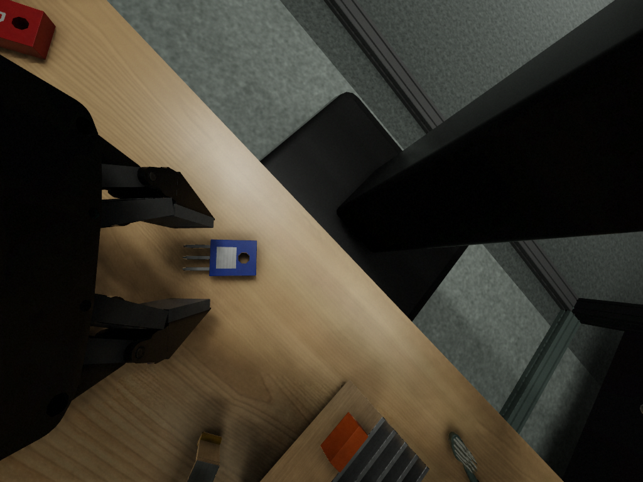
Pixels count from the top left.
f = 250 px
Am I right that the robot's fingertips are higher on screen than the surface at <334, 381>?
Yes.
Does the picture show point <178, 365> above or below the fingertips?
Below.
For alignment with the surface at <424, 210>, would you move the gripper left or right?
Right.
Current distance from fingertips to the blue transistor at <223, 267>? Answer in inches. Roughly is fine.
1 in.
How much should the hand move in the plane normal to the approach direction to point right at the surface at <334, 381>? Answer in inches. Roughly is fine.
Right: 3 in and down: 4 in.
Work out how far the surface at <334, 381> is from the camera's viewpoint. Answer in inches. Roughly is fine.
8 in.
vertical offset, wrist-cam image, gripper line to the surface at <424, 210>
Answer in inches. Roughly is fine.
Up: 3 in.
